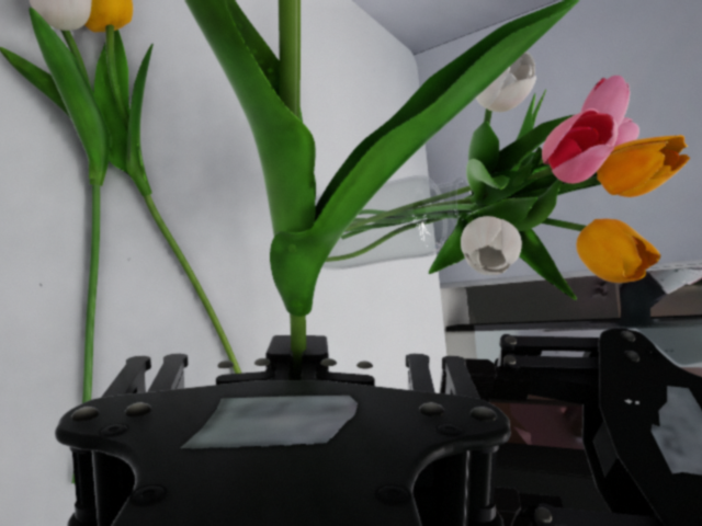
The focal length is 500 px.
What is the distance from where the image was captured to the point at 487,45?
0.10 m

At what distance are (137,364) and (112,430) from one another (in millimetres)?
47

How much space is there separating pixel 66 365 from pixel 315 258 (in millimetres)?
242

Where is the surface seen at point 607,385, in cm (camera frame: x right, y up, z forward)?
(9.1, -4.4, 18.2)

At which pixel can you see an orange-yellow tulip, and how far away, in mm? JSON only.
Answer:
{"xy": [112, 16], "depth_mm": 313}

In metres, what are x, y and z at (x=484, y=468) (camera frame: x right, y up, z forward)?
(0.027, -0.041, 0.101)

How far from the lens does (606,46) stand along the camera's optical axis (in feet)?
2.40

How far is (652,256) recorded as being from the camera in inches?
12.39

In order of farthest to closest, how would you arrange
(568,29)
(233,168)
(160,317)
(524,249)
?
(568,29) → (233,168) → (524,249) → (160,317)

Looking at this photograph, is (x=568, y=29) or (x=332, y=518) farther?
(x=568, y=29)

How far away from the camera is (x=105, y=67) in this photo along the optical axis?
13.25 inches

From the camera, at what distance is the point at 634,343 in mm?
196

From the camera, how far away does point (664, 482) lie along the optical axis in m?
0.15

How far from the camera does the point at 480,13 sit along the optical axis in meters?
0.77

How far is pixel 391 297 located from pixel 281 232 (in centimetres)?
56.1

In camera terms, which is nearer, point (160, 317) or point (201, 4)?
point (201, 4)

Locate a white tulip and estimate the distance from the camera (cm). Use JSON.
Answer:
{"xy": [54, 86], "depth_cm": 29.2}

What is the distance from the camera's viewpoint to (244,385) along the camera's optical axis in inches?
4.51

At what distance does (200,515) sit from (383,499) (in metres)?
0.03
